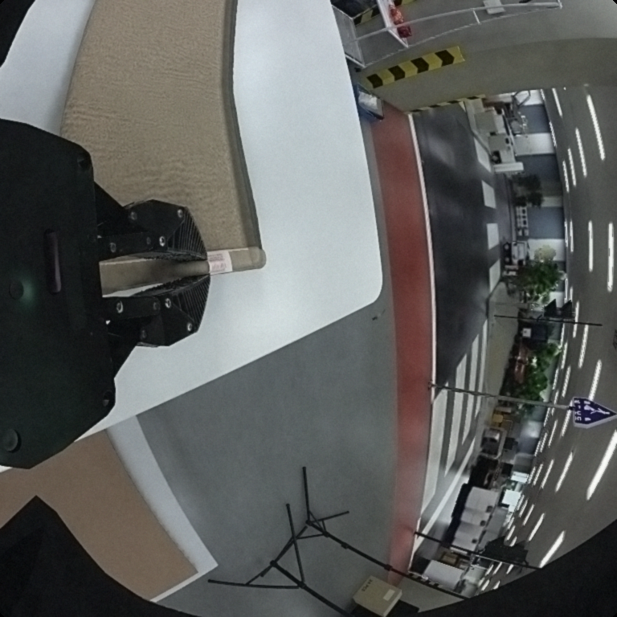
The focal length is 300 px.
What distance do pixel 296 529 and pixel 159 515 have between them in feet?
4.580

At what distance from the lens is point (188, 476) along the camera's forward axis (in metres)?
1.042

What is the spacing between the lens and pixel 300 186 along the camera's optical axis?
0.340 m

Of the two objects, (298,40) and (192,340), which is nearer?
(192,340)

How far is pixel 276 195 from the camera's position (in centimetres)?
31.5

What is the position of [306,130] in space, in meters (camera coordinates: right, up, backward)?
(-0.003, 0.230, -0.338)

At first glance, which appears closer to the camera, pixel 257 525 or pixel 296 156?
pixel 296 156

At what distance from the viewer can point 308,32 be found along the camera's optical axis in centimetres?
32.1

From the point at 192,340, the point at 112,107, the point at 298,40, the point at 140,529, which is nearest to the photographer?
the point at 112,107

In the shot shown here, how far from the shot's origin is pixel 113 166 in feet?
0.550

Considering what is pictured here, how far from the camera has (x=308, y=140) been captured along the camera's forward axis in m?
0.343

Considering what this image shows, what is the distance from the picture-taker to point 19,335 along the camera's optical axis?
43 millimetres

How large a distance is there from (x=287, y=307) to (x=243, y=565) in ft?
5.802

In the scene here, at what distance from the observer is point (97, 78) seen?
0.481ft

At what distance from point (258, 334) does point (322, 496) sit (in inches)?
73.29

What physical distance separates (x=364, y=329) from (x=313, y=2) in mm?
1753

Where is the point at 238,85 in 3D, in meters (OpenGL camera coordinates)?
(-0.078, 0.246, -0.260)

